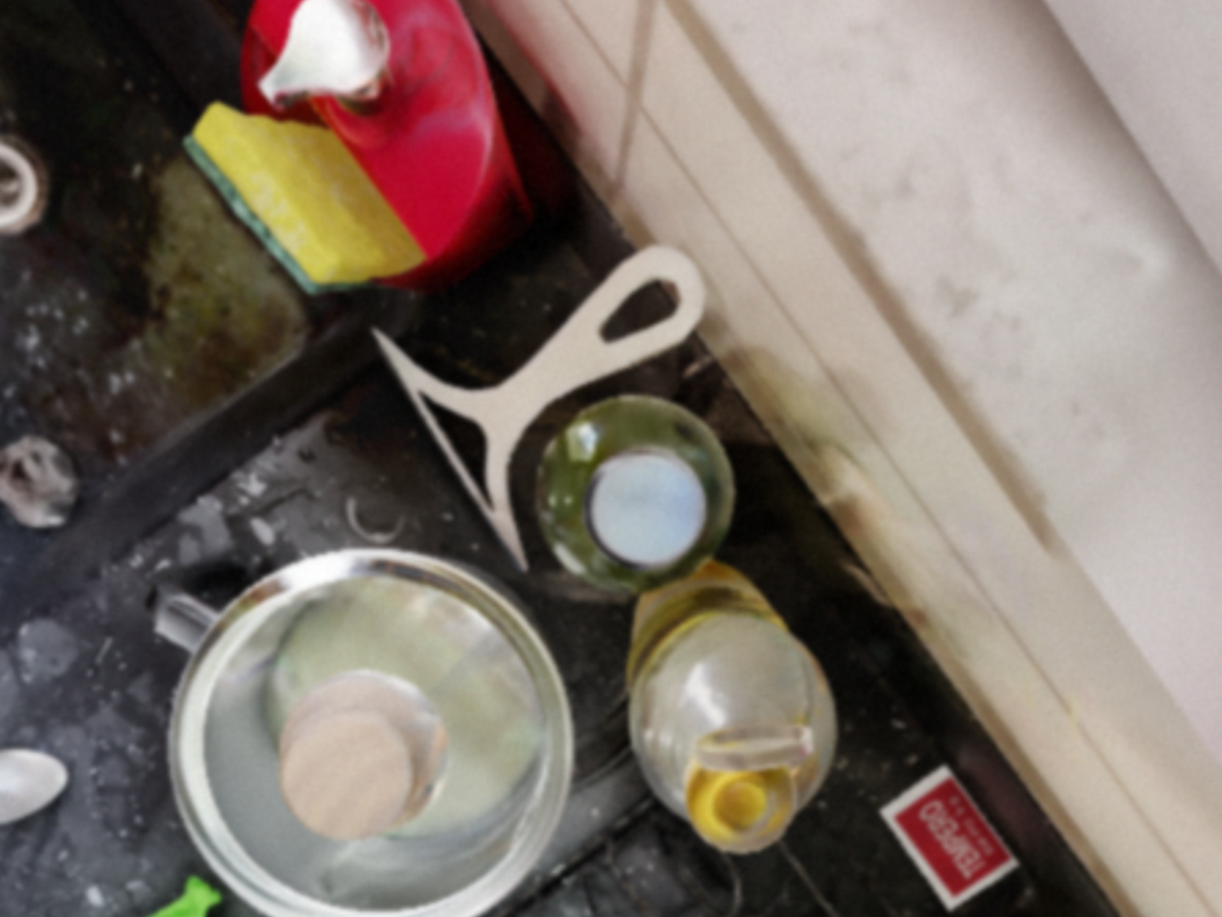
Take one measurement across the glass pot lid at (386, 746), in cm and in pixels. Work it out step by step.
Physical span: about 17.4 cm
Opposite edges: (170, 746), (573, 746)
Span in the image = 573 - 170 = 403 px
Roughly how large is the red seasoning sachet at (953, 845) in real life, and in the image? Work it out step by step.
Physical span: about 7.5 cm
Opposite edges: (913, 788), (983, 886)
Span in the image = sqrt((983 - 913)^2 + (886 - 788)^2) = 120 px
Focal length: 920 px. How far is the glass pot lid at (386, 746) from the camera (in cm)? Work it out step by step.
Distance = focal length * physical span / span in the image = 920 * 17.4 / 403 = 39.7 cm
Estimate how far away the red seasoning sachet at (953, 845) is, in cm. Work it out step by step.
Distance = focal length * physical span / span in the image = 920 * 7.5 / 120 = 57.5 cm
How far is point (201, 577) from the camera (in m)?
0.456
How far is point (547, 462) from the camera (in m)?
0.321
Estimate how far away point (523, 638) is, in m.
0.406
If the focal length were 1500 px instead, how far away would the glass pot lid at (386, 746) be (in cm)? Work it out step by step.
Distance = focal length * physical span / span in the image = 1500 * 17.4 / 403 = 64.8 cm
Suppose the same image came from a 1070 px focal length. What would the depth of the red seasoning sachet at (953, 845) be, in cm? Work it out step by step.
Distance = focal length * physical span / span in the image = 1070 * 7.5 / 120 = 66.9 cm
